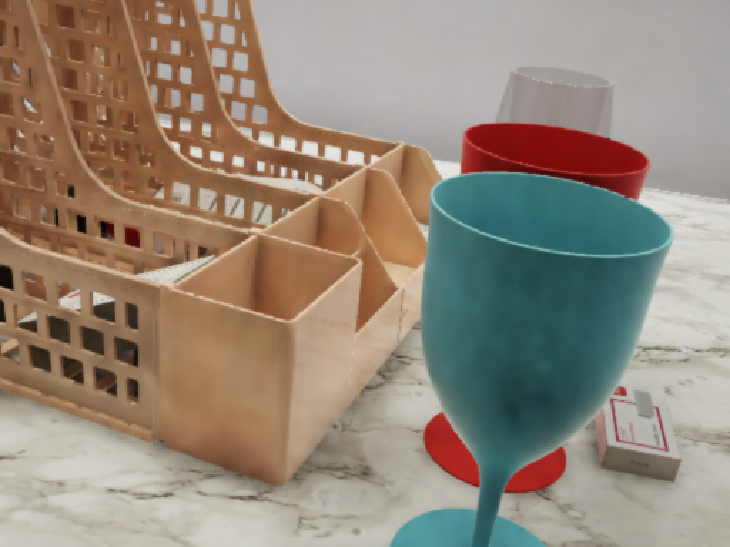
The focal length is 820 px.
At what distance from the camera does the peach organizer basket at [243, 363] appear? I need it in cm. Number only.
37.2
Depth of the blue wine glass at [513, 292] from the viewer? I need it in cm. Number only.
25.8
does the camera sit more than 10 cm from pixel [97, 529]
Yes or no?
yes
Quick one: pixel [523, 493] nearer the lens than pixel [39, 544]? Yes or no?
no
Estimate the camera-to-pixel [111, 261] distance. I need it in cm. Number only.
49.0
